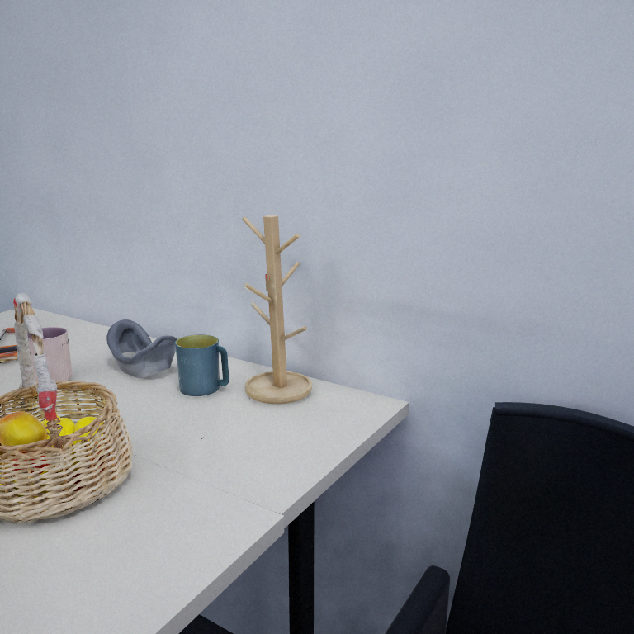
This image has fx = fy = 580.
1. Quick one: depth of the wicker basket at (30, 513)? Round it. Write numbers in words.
seventy centimetres
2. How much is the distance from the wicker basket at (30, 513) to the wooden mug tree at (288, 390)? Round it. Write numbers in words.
forty-nine centimetres
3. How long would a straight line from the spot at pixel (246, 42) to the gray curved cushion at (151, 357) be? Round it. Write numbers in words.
sixty-one centimetres
